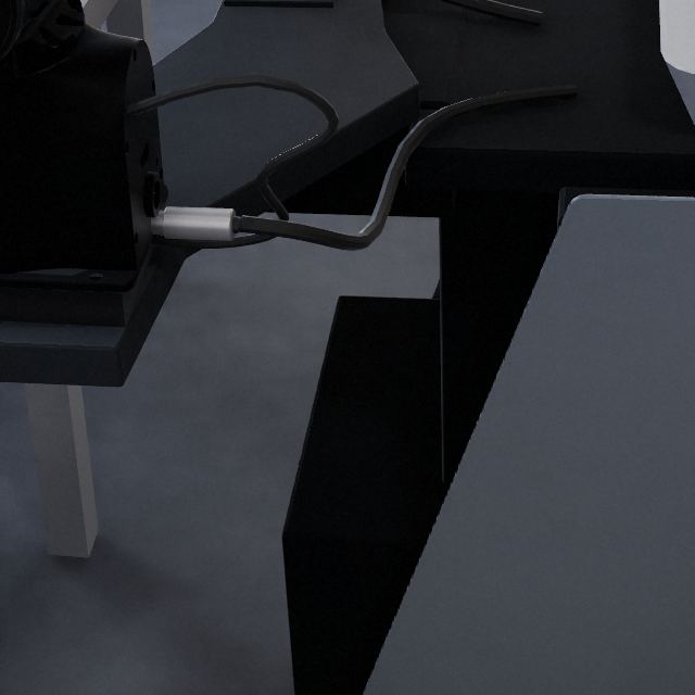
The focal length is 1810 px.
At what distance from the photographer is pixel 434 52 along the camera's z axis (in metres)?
0.950

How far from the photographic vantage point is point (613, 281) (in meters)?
0.848

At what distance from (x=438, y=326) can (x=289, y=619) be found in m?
0.241

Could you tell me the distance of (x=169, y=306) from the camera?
210.7 centimetres

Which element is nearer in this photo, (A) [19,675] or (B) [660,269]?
(B) [660,269]

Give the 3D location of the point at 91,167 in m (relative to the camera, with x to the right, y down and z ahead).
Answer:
(-0.096, -0.067, 0.681)

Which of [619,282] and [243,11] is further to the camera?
[243,11]

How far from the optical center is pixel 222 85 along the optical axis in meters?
0.671

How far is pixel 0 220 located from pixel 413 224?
1578 mm

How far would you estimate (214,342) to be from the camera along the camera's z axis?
2048 millimetres

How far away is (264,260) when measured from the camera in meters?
2.187

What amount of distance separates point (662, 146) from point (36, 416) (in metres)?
0.918

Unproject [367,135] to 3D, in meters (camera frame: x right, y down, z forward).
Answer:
(0.010, -0.101, 0.861)

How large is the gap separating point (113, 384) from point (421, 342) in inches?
20.19

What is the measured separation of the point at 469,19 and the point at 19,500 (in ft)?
3.235

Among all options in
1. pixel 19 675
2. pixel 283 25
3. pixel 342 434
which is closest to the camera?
pixel 283 25

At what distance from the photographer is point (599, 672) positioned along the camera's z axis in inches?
39.10

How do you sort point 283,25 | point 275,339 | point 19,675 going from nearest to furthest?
1. point 283,25
2. point 19,675
3. point 275,339

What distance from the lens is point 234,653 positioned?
1.652 metres

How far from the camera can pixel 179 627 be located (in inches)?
66.13

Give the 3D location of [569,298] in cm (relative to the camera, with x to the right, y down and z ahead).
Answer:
(10.5, -2.3, 85.6)

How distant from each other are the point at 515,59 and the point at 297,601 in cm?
35.1
